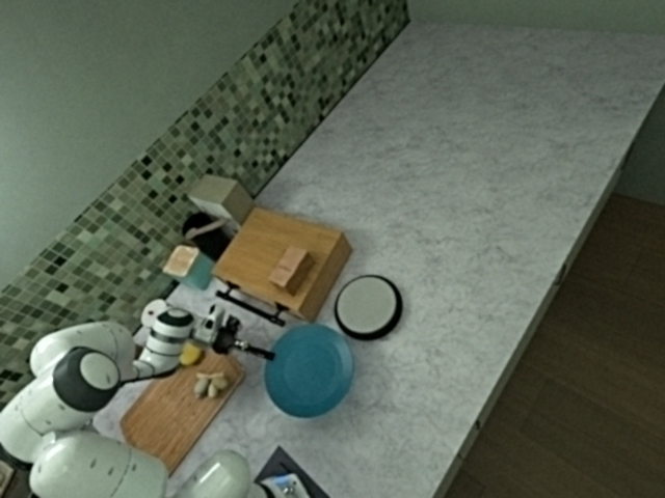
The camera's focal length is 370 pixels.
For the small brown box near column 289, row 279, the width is 0.096 m.
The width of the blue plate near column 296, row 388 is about 0.258 m.
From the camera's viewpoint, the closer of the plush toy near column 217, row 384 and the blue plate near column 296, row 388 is the blue plate.
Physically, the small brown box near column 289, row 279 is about 0.147 m in length.
